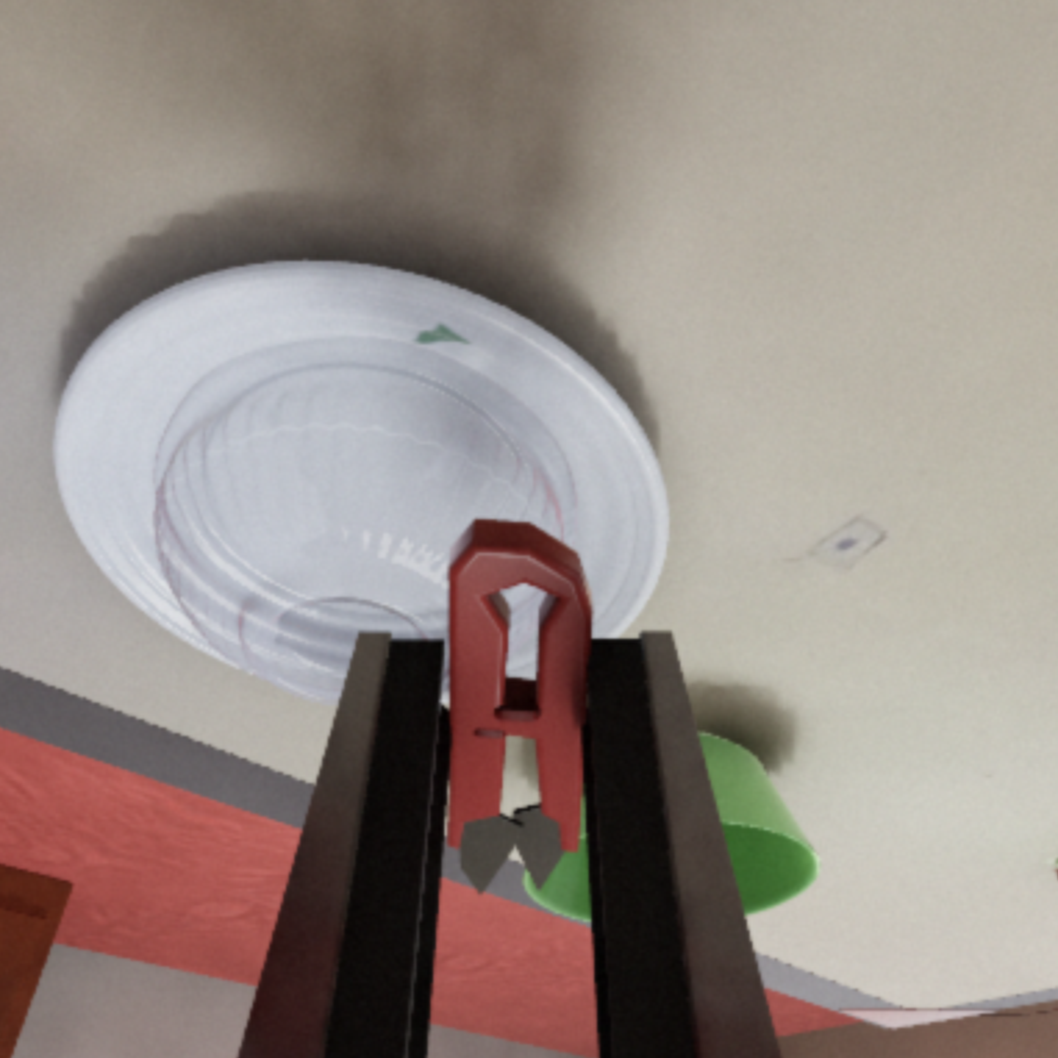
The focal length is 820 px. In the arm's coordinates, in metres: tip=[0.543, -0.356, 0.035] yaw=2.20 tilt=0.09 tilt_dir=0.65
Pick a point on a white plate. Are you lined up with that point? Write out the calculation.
White plate: at (601, 429)
Going straight down, the gripper lands at: (518, 416)
Error right in the image ≈ 0.016 m
Error up in the image ≈ 0.001 m
Image right, in the arm's axes = (cos(yaw), sin(yaw)) = (cos(2.20), sin(2.20)) = (-0.589, 0.808)
Image up, in the arm's axes = (-sin(yaw), cos(yaw)) = (-0.808, -0.589)
Move = error right × image right + error up × image up = 0.016 × (-0.589, 0.808) + 0.001 × (-0.808, -0.589) = (-0.010, 0.012) m
Goal = tip + move = (0.543, -0.356) + (-0.010, 0.012) = (0.533, -0.344) m
Length of the move = √((-0.010)² + 0.012²) = 0.016 m
Lined up (within 0.02 m)? 0.016 < 0.02, so yes
